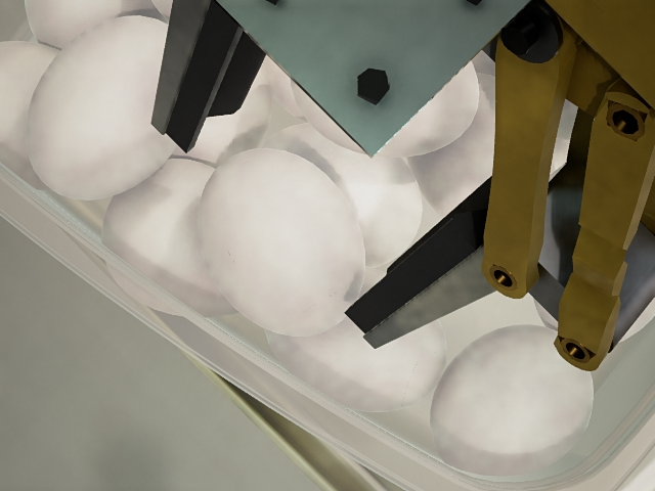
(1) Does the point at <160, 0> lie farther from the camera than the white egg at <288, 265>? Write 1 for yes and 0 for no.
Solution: 1
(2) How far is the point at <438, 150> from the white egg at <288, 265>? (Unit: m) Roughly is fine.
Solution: About 0.08 m
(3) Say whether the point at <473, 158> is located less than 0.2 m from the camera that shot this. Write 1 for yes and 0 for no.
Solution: 0
